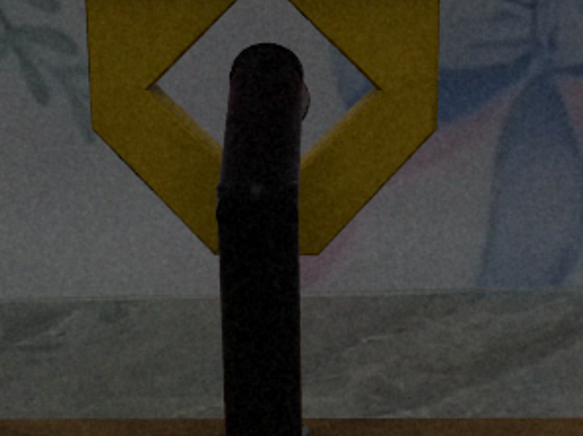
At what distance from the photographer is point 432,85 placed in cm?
10.9

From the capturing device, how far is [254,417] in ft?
0.243

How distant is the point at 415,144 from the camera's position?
11.0cm

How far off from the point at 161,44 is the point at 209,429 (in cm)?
3.2

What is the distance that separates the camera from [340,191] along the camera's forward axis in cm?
11.1

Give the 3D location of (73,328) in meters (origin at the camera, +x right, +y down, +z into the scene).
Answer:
(-0.059, 0.030, 0.398)

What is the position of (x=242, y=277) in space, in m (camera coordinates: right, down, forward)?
(-0.002, 0.003, 0.072)

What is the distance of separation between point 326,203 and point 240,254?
0.134 feet

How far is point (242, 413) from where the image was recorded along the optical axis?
7.4 centimetres

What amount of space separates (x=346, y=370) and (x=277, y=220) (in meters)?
0.303

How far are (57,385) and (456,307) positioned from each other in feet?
0.372

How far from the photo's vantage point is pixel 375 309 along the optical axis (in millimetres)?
408

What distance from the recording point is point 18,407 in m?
0.354

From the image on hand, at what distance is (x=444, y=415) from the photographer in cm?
34.7

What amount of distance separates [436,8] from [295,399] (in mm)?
42

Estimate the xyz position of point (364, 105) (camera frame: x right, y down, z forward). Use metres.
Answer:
(0.005, -0.008, 0.110)

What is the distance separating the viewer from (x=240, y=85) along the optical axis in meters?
0.077
